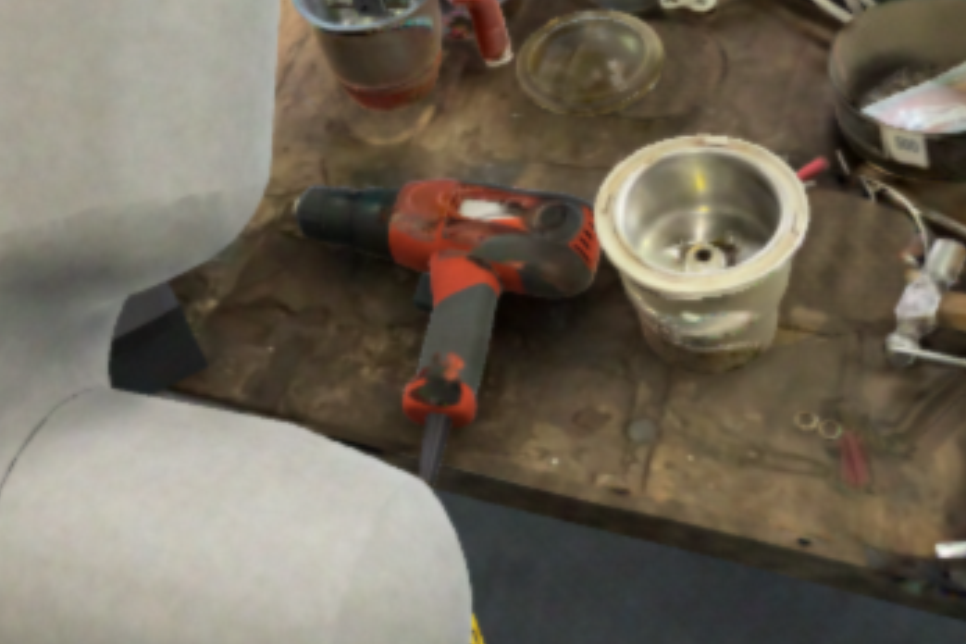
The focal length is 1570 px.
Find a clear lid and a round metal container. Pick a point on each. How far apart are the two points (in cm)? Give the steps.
Clear lid: pixel (603, 70), depth ≈ 115.9 cm
Round metal container: pixel (859, 54), depth ≈ 110.7 cm
Gap in the image plane ≈ 17.1 cm
Depth gap = 115.9 - 110.7 = 5.2 cm
Distance = √(gap in the image plane² + depth gap²) = √(17.1² + 5.2²) = 17.9 cm
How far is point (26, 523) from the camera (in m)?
0.446
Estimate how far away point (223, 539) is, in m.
0.427
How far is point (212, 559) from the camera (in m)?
0.424
